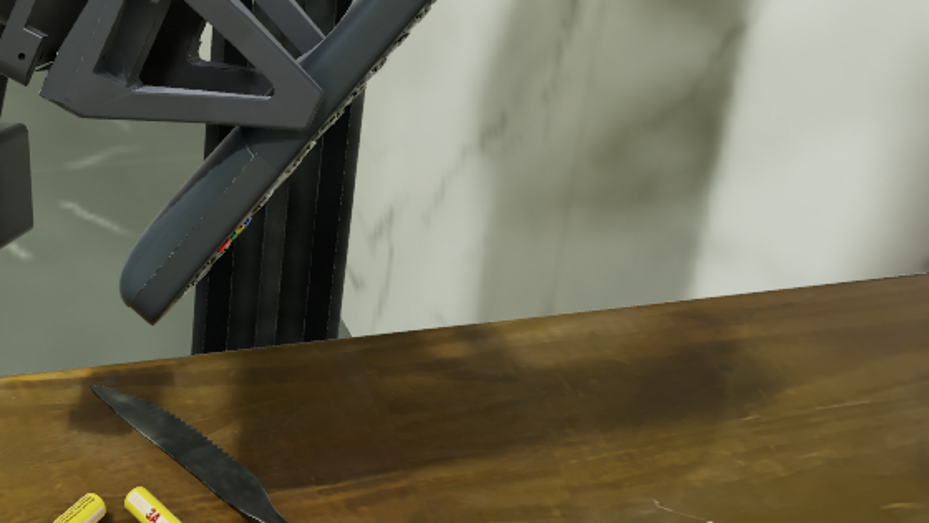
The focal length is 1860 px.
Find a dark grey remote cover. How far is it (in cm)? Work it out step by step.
Location: (189, 200)
Opposite edges: (119, 288), (245, 138)
Apparent size = √((245 − 119)² + (288 − 138)²) = 196 px
Real size ≈ 7.1 cm
Depth = focal length × real size ÷ apparent size = 1860 × 7.1 ÷ 196 = 67.4 cm
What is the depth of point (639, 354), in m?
0.807
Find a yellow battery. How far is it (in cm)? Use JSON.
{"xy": [160, 513], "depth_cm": 67.7}
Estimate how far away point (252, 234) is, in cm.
125.3
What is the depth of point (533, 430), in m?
0.754
